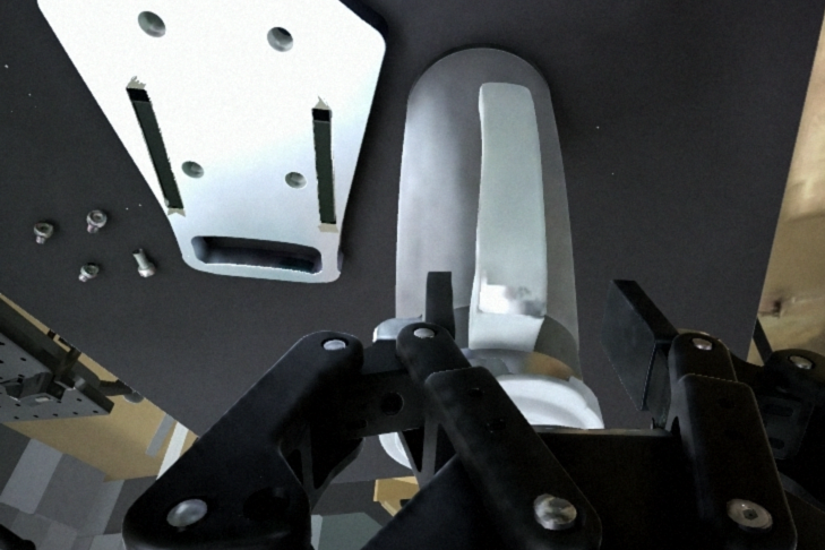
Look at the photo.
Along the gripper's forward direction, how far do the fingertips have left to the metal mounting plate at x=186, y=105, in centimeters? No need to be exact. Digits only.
21
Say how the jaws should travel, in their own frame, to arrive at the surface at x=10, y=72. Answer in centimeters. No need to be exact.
left by 30, up by 6, forward by 23
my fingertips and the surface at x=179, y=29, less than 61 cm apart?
yes
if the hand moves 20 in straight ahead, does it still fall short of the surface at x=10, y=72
no
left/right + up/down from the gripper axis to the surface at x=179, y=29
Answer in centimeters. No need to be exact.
left by 17, up by 8
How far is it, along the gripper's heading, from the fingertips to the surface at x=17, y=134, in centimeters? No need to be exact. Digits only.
25
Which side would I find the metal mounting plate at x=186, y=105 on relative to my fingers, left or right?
left
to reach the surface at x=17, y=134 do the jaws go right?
no
